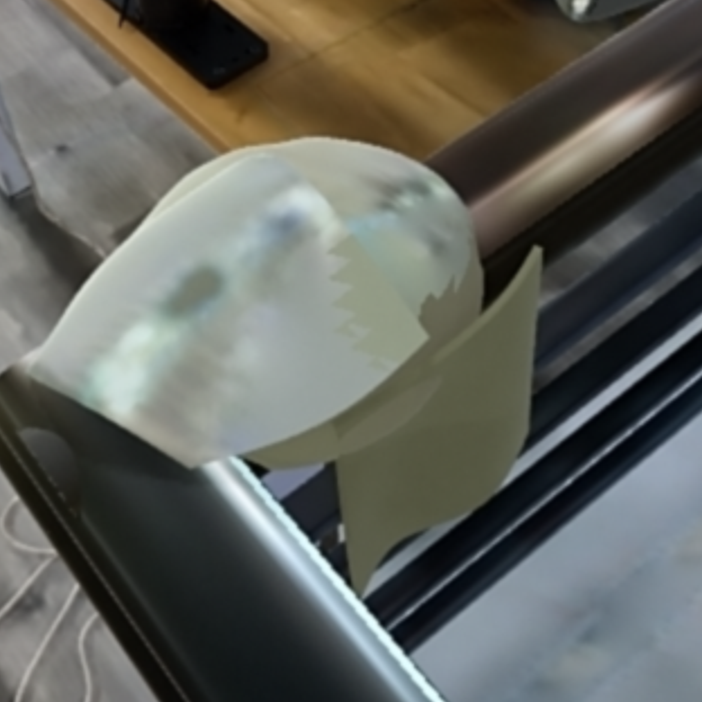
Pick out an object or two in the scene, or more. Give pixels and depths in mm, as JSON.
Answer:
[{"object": "cream cloth", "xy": [410, 388], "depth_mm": 486}]

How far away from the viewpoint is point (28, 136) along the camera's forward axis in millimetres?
1917

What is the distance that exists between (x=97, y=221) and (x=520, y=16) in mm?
1031

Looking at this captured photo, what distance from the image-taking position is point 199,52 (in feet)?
3.03

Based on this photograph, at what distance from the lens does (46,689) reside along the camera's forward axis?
140.0 cm

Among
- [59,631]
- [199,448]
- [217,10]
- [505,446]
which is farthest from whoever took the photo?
[59,631]

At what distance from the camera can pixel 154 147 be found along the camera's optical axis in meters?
1.90

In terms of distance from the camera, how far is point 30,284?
68.51 inches

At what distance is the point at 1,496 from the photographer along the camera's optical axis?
154.1 centimetres

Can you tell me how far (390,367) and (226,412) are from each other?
0.07m

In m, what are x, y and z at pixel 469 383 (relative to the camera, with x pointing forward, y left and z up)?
(0.541, -0.057, -0.015)

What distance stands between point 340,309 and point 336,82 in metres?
0.51

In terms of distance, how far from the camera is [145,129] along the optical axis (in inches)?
75.80

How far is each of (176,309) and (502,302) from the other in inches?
5.96

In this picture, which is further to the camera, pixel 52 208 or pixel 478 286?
pixel 52 208

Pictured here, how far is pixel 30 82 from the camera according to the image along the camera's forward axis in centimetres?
199.1

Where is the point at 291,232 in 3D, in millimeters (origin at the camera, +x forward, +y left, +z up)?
(443, 25, 49)
